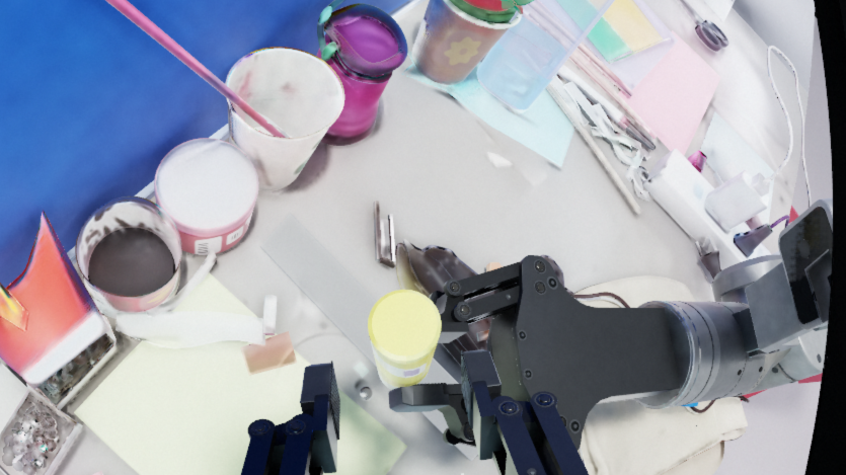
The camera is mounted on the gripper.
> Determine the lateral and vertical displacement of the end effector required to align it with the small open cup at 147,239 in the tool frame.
You'd move 14.8 centimeters to the left and 4.3 centimeters down.
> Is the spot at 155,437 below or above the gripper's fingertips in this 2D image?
In the 2D image, the spot at 155,437 is below the gripper's fingertips.
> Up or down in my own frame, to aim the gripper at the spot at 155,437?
In the end effector's frame, pointing straight at the spot at 155,437 requires the gripper to move down.
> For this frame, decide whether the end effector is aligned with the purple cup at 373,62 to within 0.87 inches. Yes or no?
no
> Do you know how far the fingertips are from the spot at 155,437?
It's 21.1 centimeters.
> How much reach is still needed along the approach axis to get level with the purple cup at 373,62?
Looks like 25.0 centimeters.
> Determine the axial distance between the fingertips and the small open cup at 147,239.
I'd say 18.1 centimeters.
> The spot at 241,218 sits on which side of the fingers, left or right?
I'd say left.
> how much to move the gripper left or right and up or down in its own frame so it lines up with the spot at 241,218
The sideways and vertical offset from the gripper's axis to the spot at 241,218 is 8.2 centimeters to the left and 2.8 centimeters down.
